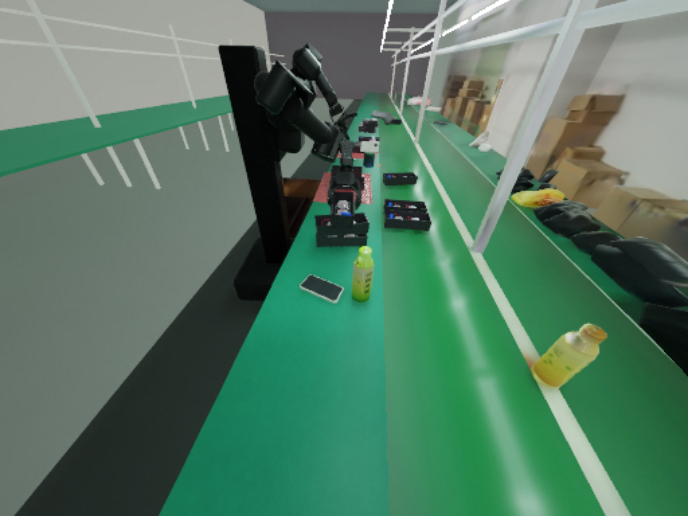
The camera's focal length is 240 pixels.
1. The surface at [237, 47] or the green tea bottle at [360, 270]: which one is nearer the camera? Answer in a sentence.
Of the surface at [237, 47] and the green tea bottle at [360, 270], the one in front from the camera's view is the green tea bottle at [360, 270].
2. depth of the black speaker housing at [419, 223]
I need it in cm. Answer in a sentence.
The black speaker housing at [419, 223] appears at a camera distance of 116.1 cm.
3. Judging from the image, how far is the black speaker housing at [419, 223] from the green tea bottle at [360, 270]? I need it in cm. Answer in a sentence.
Going straight from the black speaker housing at [419, 223] to the green tea bottle at [360, 270] covers 58.0 cm.
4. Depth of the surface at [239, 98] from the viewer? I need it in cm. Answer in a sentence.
Seen from the camera, the surface at [239, 98] lies at a depth of 112.3 cm.
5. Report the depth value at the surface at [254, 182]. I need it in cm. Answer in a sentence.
The distance from the camera to the surface at [254, 182] comes out to 136.6 cm.
